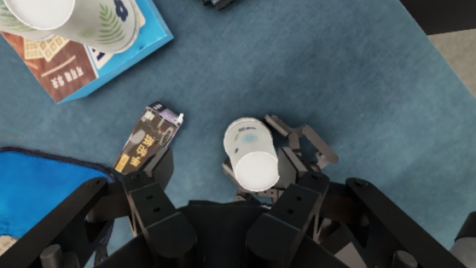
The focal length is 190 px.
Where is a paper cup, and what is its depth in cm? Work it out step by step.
Pixel: (243, 133)
Endpoints: (243, 119), (260, 191)
Size in the image = √((260 − 243)² + (191 − 119)²) = 74 px
Actual size ≈ 9.7 cm
Depth = focal length × actual size / size in the image = 190 × 9.7 / 74 = 24.9 cm
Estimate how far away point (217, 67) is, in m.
0.27
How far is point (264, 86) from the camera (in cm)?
27.3
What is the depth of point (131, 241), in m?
0.07
